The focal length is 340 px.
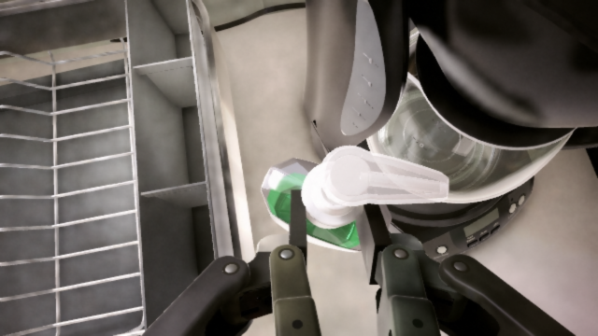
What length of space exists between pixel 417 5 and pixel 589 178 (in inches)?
14.78

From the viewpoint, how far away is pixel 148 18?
308 millimetres

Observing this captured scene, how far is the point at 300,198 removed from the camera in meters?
0.151

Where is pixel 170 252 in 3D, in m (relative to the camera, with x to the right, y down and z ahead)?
(-0.099, 0.065, 0.263)

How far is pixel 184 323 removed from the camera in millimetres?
95

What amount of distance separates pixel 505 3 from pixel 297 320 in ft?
0.355

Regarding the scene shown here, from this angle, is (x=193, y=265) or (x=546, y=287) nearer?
(x=193, y=265)

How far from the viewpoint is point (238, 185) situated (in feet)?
0.976

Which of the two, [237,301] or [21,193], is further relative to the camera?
[21,193]

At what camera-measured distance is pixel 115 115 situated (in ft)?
1.278

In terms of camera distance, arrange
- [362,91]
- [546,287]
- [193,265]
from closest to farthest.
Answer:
[362,91] → [193,265] → [546,287]

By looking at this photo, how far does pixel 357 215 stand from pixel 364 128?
0.323 feet

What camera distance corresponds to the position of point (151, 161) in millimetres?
263

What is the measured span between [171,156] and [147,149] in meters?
0.041

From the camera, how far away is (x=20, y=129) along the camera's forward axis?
388mm

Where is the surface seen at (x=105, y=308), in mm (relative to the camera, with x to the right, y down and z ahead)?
(-194, 140, 340)

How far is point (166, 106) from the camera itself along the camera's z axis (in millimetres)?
311
